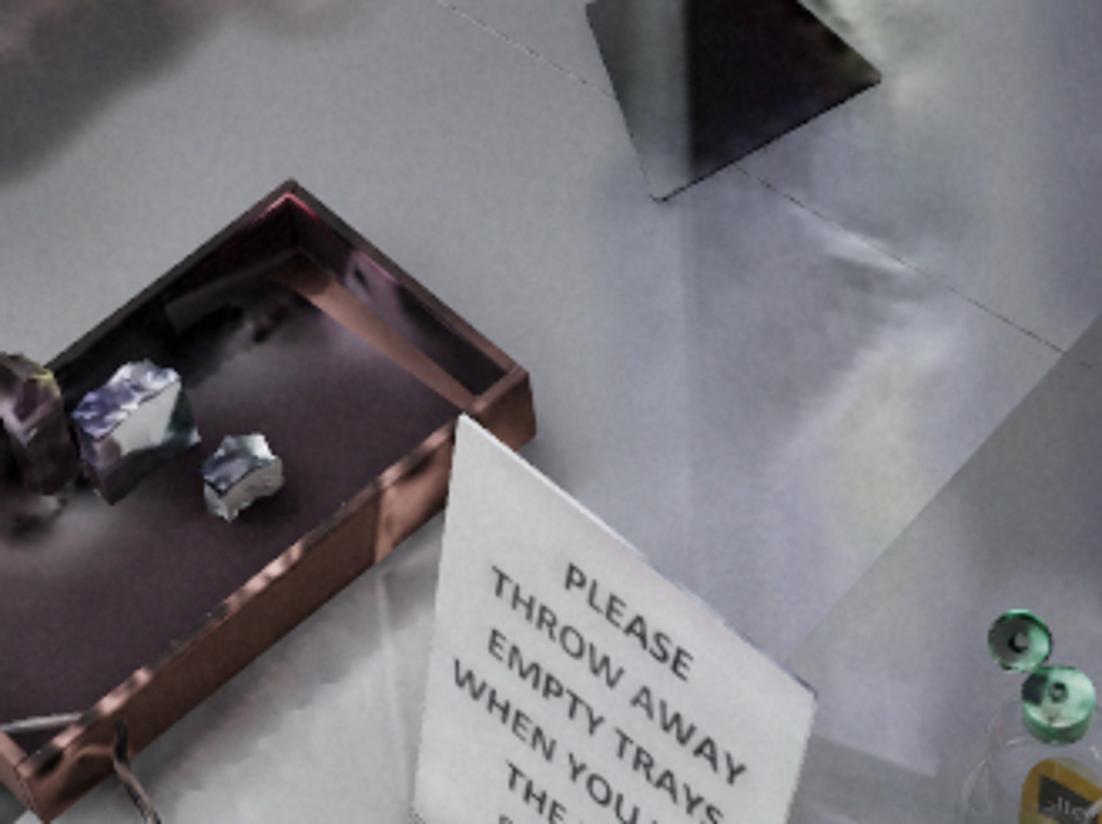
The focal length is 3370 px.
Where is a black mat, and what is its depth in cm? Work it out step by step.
Pixel: (751, 65)
Endpoints: (620, 105), (810, 10)
Span in the image = √((810 - 620)² + (105 - 10)²) = 212 px
True span ≈ 12.2 cm
Depth = focal length · true span / span in the image = 3370 · 12.2 / 212 = 193.9 cm
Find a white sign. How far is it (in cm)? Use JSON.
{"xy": [574, 641], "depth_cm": 146.1}
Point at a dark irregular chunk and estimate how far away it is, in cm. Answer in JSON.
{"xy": [28, 380], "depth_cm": 169.0}
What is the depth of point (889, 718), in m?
1.630
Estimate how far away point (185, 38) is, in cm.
192.8
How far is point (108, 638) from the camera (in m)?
1.705
